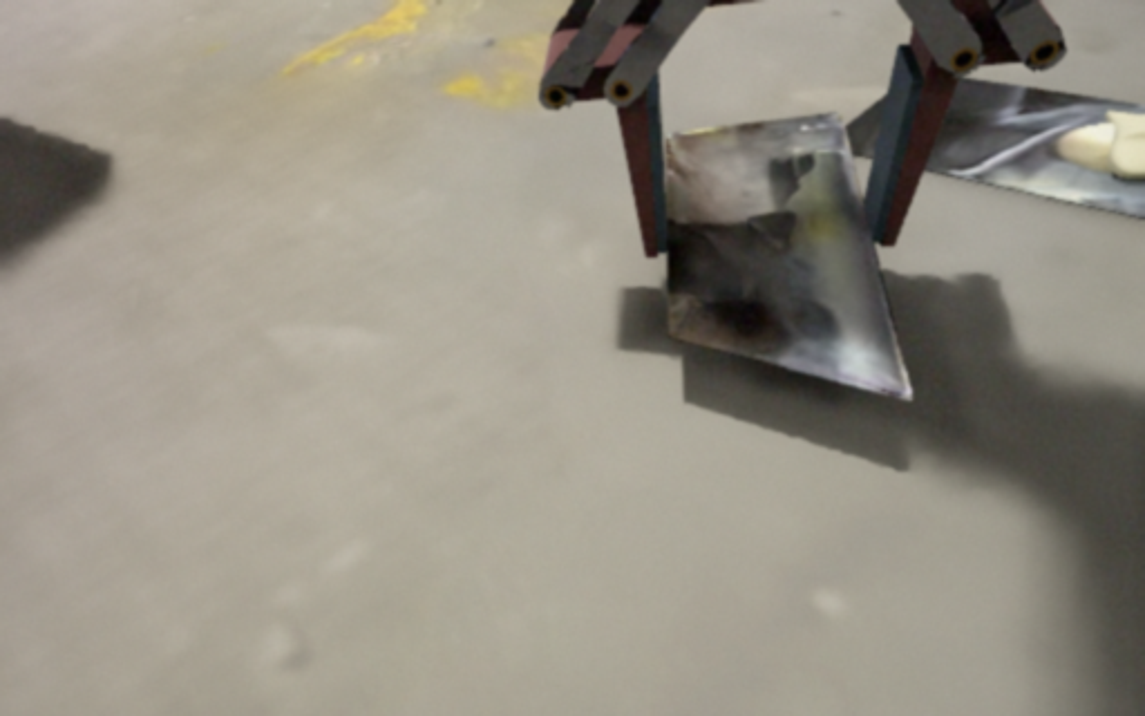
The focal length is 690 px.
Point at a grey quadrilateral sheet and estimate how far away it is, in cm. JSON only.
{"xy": [768, 168], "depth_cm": 26.1}
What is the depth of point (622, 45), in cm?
19.3
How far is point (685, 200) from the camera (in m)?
0.258
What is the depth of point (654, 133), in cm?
20.5
